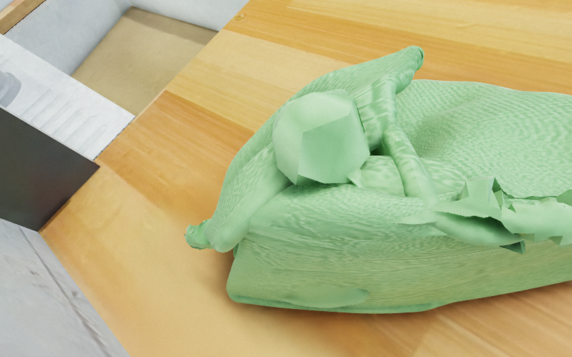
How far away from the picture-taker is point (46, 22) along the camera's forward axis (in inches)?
17.15

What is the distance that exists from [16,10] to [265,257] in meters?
0.491

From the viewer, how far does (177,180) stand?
182 mm

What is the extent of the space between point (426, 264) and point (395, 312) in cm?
4.2

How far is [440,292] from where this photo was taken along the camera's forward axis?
101 mm

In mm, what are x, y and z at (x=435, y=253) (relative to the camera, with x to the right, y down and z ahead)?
(29, 14, 65)

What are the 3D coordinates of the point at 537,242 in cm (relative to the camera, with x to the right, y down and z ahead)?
(4.9, 1.3, 6.5)

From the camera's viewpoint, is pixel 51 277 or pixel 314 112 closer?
pixel 314 112

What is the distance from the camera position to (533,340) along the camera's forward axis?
0.324ft

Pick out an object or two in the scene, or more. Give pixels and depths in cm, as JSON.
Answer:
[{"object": "green towel", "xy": [337, 163], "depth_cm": 6.5}]

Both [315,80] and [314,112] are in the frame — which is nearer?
[314,112]

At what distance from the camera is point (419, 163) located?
6.3 centimetres

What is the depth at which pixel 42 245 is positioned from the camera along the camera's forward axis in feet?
0.609

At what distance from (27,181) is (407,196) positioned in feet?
0.650

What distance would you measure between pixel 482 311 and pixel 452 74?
4.15 inches

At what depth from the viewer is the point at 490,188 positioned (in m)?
0.054

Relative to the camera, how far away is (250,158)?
0.103 m
